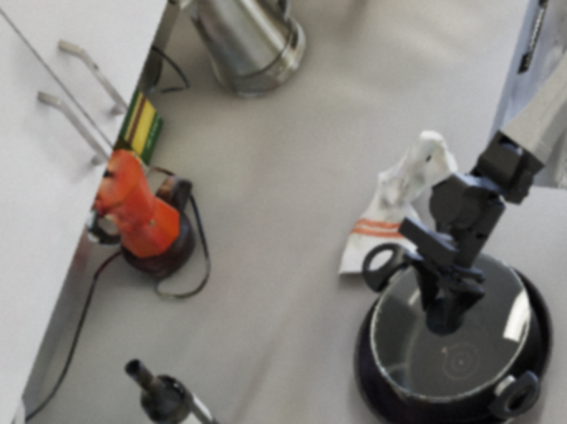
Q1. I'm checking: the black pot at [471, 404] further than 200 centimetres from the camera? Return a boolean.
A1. true

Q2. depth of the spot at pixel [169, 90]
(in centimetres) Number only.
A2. 391

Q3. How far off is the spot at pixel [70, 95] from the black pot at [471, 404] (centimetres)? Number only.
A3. 75

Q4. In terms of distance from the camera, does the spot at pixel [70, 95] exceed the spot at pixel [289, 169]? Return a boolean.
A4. false

